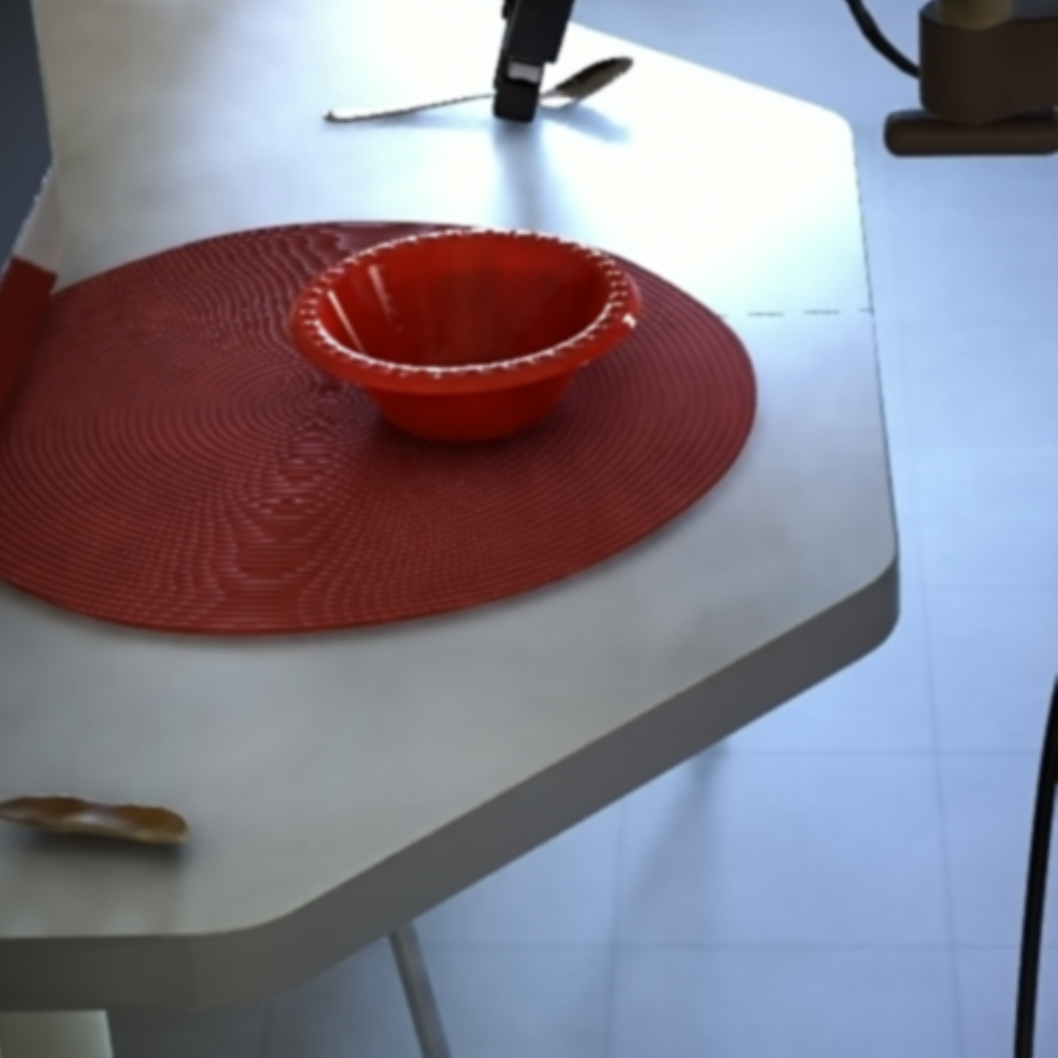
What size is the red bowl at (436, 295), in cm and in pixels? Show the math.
True span ≈ 14.1 cm
Edges: (290, 336), (624, 336)
Span in the image = 624 - 290 = 334 px
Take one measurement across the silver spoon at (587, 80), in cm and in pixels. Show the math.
True span ≈ 5.2 cm
Edges: (543, 106), (630, 57)
Span in the image = sqrt((630 - 543)^2 + (106 - 57)^2) = 100 px
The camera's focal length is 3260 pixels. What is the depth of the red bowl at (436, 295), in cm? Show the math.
Distance from the camera = focal length * true span / span in the image = 3260 * 14.1 / 334 = 137.6 cm
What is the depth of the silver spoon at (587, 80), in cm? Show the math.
Distance from the camera = focal length * true span / span in the image = 3260 * 5.2 / 100 = 169.5 cm
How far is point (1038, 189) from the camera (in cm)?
324.3
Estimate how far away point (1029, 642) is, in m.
2.529
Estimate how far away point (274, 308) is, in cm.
151.1
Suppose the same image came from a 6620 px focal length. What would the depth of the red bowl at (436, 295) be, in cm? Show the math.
Distance from the camera = focal length * true span / span in the image = 6620 * 14.1 / 334 = 279.5 cm
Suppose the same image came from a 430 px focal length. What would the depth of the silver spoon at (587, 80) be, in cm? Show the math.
Distance from the camera = focal length * true span / span in the image = 430 * 5.2 / 100 = 22.4 cm
